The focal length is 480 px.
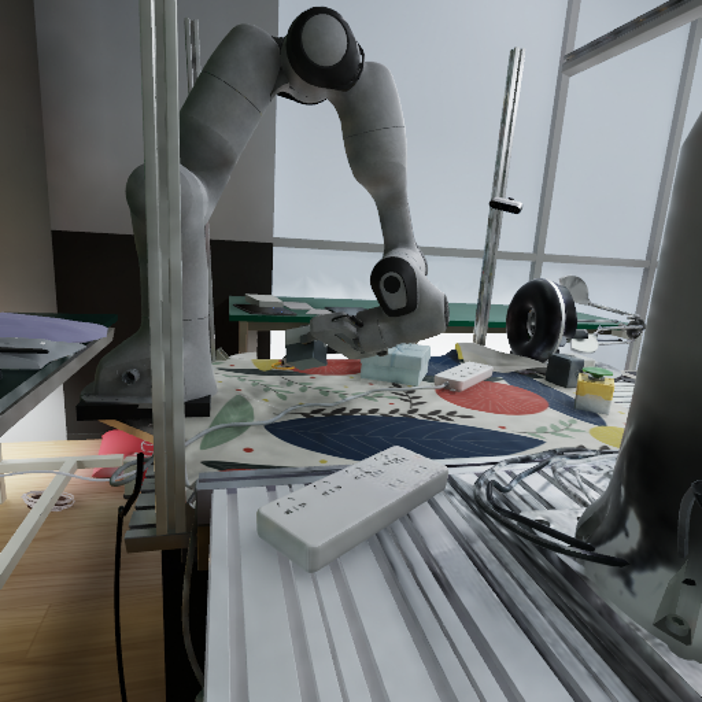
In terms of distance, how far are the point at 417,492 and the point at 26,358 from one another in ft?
3.323

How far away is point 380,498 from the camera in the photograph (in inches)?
17.41

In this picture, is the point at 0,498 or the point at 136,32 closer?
the point at 0,498

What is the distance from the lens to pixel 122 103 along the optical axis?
2186 millimetres

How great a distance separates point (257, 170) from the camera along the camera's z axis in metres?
2.392

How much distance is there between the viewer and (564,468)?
591mm

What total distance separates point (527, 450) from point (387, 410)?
0.277 meters

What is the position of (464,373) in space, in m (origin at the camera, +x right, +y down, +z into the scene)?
(0.277, 0.055, 1.174)

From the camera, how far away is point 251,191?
7.898 feet

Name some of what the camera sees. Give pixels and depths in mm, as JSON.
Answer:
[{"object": "green push button box", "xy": [587, 398], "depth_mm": 1033}, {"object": "white power strip", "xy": [325, 509], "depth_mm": 419}, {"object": "light blue gift box", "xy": [392, 373], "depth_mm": 1155}]

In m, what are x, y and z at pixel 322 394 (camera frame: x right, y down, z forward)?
(-0.061, 0.094, 1.045)

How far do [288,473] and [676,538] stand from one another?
35.6 centimetres

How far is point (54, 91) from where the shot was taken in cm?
211.2

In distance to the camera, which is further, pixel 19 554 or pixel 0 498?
pixel 0 498

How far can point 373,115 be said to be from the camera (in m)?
0.786

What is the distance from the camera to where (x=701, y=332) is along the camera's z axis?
0.299 metres

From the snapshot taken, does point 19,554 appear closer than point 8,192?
Yes

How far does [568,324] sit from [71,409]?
7.667 feet
